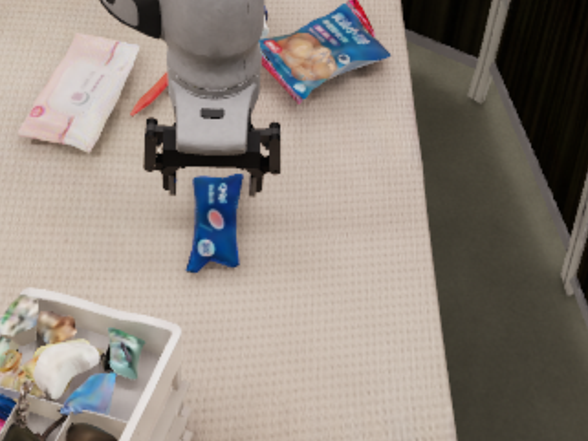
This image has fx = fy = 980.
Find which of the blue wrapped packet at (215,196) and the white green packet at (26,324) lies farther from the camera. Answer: the blue wrapped packet
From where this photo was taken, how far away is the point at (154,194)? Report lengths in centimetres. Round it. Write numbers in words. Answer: one hundred twenty centimetres
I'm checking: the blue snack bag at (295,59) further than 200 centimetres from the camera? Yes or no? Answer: no
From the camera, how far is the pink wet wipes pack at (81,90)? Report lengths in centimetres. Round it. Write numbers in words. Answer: one hundred twenty-four centimetres
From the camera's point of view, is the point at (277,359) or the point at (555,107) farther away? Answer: the point at (555,107)
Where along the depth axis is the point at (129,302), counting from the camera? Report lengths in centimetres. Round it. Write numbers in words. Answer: one hundred twelve centimetres
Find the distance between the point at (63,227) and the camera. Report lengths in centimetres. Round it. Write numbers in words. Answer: one hundred seventeen centimetres
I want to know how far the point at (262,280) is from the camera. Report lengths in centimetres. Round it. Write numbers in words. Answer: one hundred fourteen centimetres
